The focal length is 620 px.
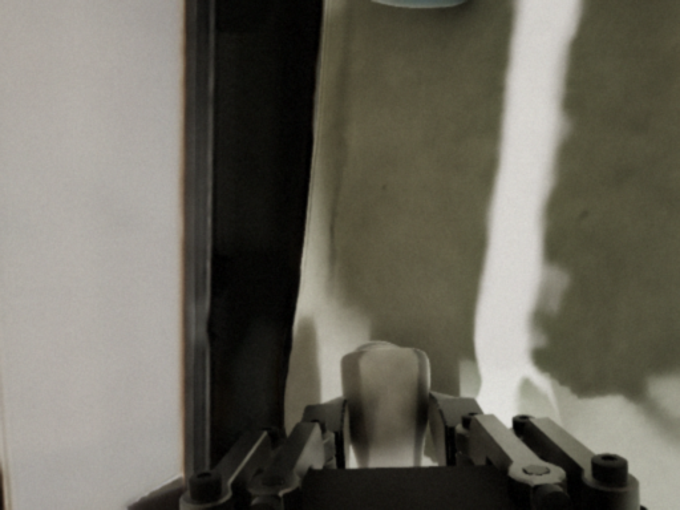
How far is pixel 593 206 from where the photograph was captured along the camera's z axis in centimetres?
20.4

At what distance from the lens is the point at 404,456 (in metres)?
0.208

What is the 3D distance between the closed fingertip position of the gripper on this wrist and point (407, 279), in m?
0.066

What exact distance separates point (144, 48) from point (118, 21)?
15mm

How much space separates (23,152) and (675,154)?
0.247m

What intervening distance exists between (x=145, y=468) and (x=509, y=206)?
234 millimetres

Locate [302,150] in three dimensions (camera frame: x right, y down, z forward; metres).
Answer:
(-0.020, -0.054, 0.320)

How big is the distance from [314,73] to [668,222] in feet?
0.624

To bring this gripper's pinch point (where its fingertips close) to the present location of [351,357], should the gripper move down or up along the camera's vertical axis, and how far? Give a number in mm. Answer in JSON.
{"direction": "up", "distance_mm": 19}

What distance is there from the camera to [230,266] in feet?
1.021

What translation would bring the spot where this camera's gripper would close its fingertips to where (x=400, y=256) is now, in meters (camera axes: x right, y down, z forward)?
(0.010, -0.054, 0.048)

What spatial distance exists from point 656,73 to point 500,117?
59 millimetres

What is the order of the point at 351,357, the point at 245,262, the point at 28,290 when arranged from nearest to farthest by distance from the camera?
the point at 351,357 < the point at 28,290 < the point at 245,262

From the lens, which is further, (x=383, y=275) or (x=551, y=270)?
(x=383, y=275)

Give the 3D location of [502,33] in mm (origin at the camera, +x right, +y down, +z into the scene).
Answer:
(60, -82, 227)

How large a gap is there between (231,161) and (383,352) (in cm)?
13.5

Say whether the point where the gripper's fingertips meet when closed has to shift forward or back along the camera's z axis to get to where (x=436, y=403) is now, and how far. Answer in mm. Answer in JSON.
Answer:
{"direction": "back", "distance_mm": 39}

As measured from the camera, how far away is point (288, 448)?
0.461 ft

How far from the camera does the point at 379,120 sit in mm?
283

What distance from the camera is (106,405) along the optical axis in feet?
1.012

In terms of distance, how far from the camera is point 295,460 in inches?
5.24

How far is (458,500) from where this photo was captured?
0.408 ft

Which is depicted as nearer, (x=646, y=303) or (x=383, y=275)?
(x=646, y=303)

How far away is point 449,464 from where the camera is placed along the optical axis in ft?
0.566

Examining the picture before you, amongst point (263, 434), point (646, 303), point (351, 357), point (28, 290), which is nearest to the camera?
point (263, 434)

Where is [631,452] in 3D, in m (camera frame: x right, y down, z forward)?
(0.092, 0.062, 0.195)

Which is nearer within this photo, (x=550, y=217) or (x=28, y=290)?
(x=550, y=217)
